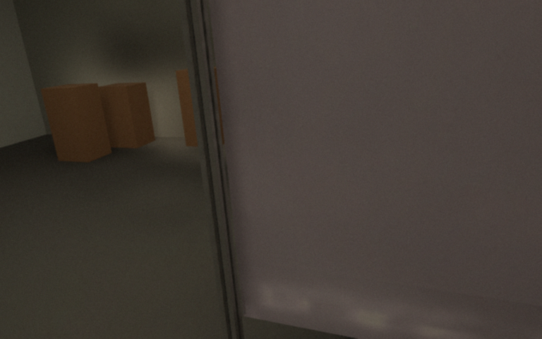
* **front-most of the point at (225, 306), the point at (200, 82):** The point at (200, 82)
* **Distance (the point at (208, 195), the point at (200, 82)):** 18.3 cm
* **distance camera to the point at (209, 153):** 63.4 cm
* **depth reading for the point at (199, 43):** 57.8 cm
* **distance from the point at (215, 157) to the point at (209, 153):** 1.2 cm
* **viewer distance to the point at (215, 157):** 63.3 cm
